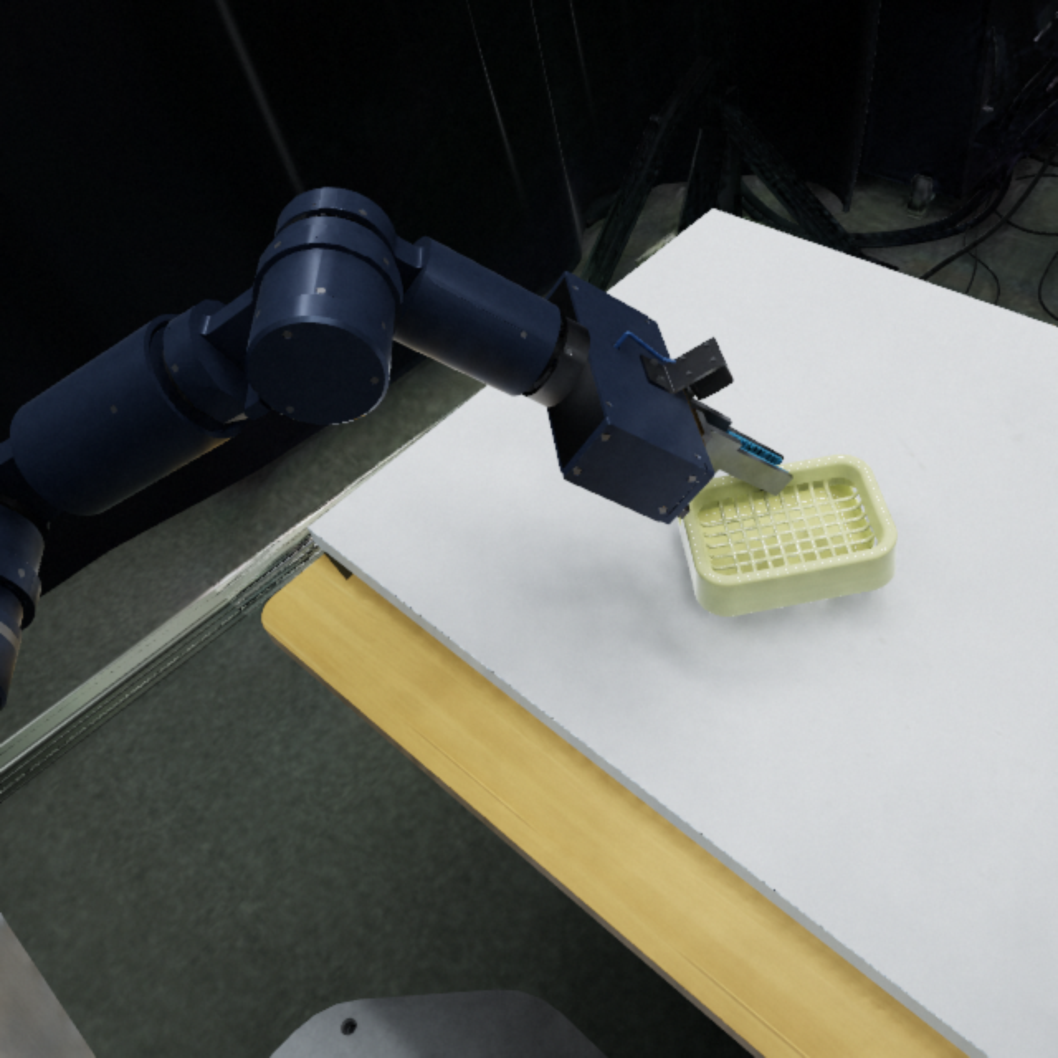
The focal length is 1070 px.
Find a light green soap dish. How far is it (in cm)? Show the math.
Position in the image: (782, 589)
Edges: (686, 553), (890, 515)
Size in pixels = sqrt((890 - 686)^2 + (553 - 515)^2) = 208 px
Real size ≈ 12.5 cm
Distance = focal length * real size / size in pixels = 1070 * 12.5 / 208 = 64.3 cm
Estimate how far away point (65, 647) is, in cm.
170.0
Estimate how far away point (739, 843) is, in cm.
60.4
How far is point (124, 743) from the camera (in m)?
1.552
